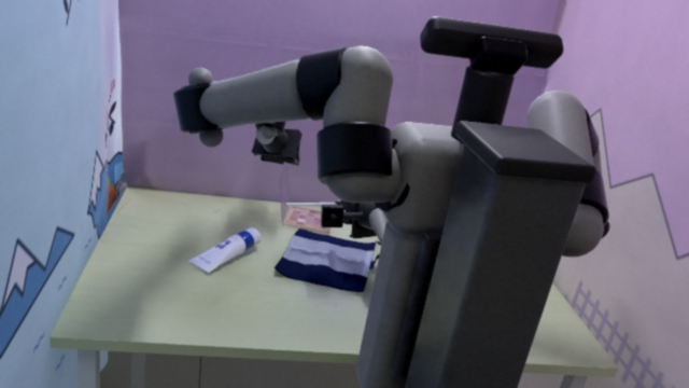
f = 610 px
Taking depth into account, the spot at (520, 233) and the pink eyeshadow palette @ (296, 219) are 900 mm apart.
Of the spot at (457, 361) and the pink eyeshadow palette @ (296, 219), nearest the camera position is the spot at (457, 361).
The spot at (520, 233) appears at a camera distance of 640 mm.
